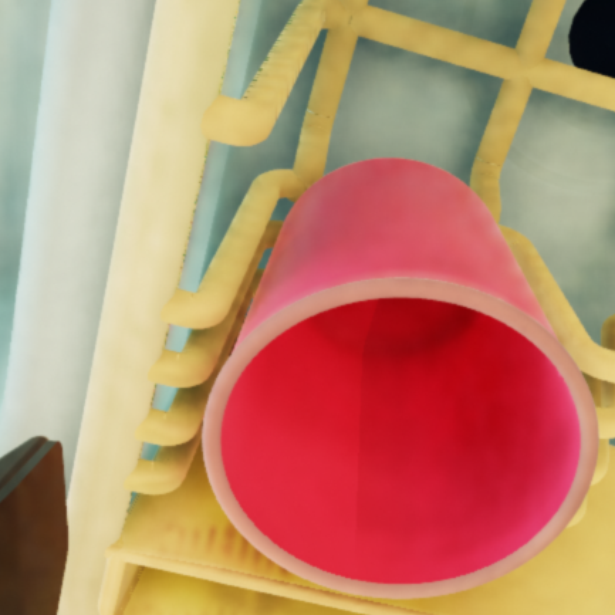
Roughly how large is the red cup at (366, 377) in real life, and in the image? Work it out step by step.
Physical size ~ 4.9 cm
Edge pixels: (281, 228), (483, 583)
Size in pixels = sqrt((483 - 281)**2 + (583 - 228)**2) = 408 px
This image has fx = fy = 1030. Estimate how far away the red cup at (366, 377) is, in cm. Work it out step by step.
Distance from the camera = focal length * physical size / size in pixels = 1030 * 4.9 / 408 = 12.4 cm
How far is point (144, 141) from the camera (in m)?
0.102
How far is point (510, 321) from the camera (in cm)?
10.2
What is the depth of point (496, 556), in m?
0.121
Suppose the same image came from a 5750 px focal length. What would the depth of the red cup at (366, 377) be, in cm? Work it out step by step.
Distance from the camera = focal length * physical size / size in pixels = 5750 * 4.9 / 408 = 69.1 cm
